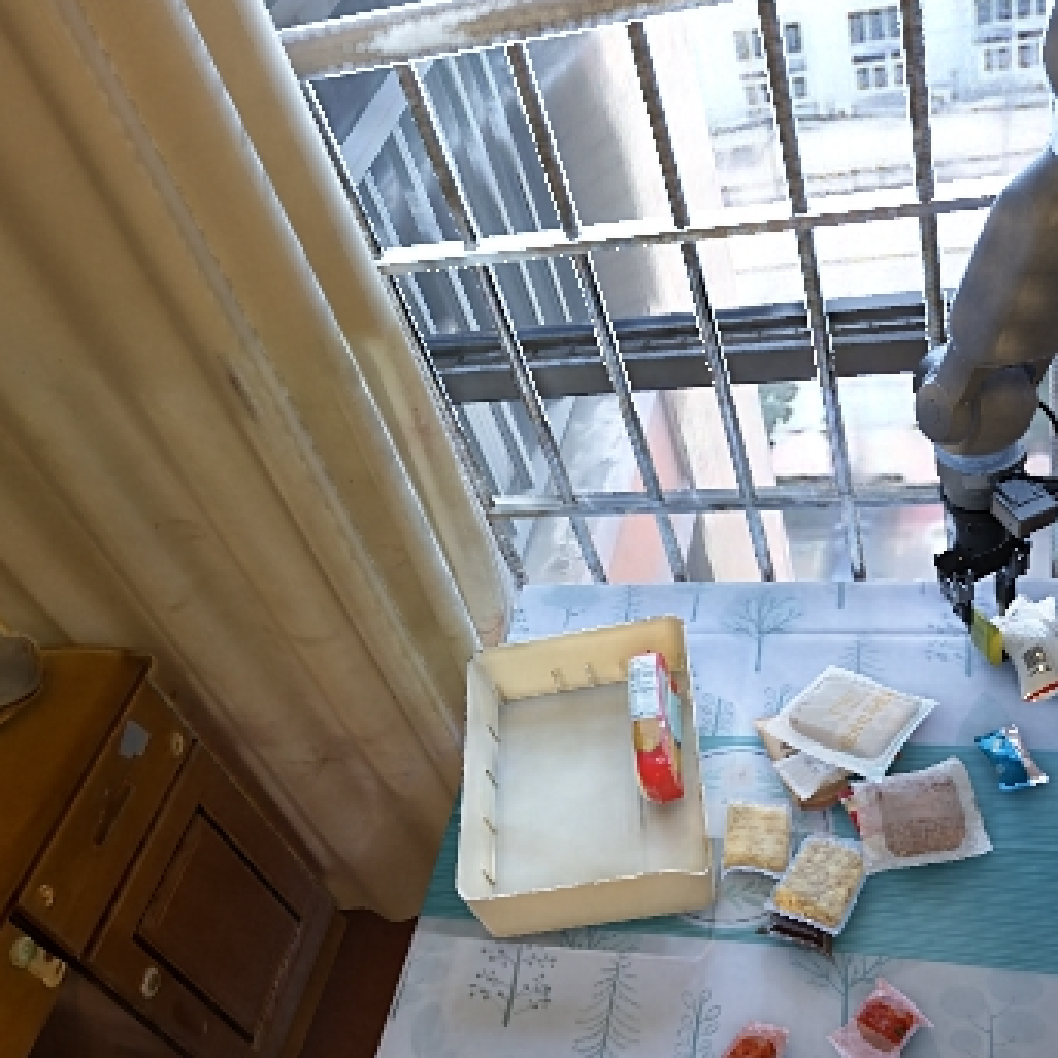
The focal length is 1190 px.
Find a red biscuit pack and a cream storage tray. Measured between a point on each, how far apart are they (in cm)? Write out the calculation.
Red biscuit pack: at (663, 713), depth ≈ 126.7 cm
Cream storage tray: at (592, 852), depth ≈ 124.3 cm
Gap across the image ≈ 16.1 cm
Depth gap = 126.7 − 124.3 = 2.4 cm
Distance = √(gap across the image² + depth gap²) = √(16.1² + 2.4²) = 16.3 cm
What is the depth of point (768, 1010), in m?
1.08
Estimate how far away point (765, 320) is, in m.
1.37
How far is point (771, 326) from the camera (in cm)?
137.5
